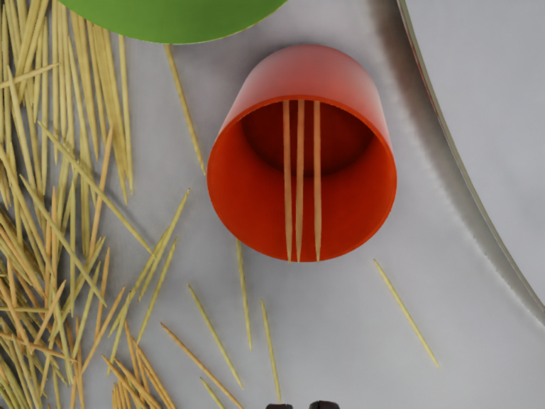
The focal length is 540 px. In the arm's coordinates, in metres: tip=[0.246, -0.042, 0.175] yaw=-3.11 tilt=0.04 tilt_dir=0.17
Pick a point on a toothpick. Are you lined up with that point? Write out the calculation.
Toothpick: at (430, 353)
Spot straight below the gripper: (316, 182)
Offset right in the image: about 0.048 m
Offset up in the image: about -0.073 m
Image right, in the arm's axes = (cos(yaw), sin(yaw)) = (cos(-3.11), sin(-3.11)) = (-1.000, -0.032)
Image up, in the arm's axes = (-sin(yaw), cos(yaw)) = (0.032, -1.000)
Move = offset right * image right + offset up * image up = 0.048 * (-1.000, -0.032) + (-0.073) * (0.032, -1.000) = (-0.050, 0.071) m
Goal = tip + move = (0.246, -0.042) + (-0.050, 0.071) = (0.196, 0.029) m
Length of the move = sqrt((-0.050)^2 + 0.071^2) = 0.087 m
Lined up (within 0.02 m)? 0.087 >= 0.02, so no
